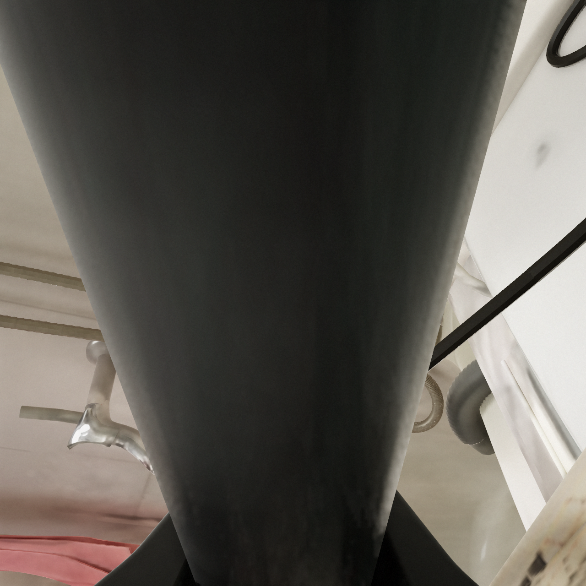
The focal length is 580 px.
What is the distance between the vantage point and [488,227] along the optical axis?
1.075ft

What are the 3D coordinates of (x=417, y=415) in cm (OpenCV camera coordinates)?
(16.8, 16.5, 77.9)

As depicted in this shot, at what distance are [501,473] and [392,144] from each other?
95.4 centimetres

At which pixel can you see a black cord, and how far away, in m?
[571, 241], 0.175 m

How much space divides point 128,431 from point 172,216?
26.62 inches

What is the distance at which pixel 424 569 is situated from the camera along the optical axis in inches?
2.79

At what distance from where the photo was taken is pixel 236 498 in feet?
0.145

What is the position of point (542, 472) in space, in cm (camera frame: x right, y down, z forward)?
(13.4, 9.7, 31.1)

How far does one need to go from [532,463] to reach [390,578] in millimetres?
276

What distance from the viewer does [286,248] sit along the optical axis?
0.025 m

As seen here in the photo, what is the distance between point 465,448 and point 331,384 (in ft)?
2.869

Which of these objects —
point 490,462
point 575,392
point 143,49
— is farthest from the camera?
point 490,462

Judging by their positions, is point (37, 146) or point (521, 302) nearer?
point (37, 146)

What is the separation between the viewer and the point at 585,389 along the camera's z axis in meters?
0.253

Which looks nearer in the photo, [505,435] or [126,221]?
[126,221]

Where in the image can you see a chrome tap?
(93, 421)

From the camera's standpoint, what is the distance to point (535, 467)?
0.316 meters

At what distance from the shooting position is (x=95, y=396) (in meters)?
0.676

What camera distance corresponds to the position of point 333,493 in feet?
0.141
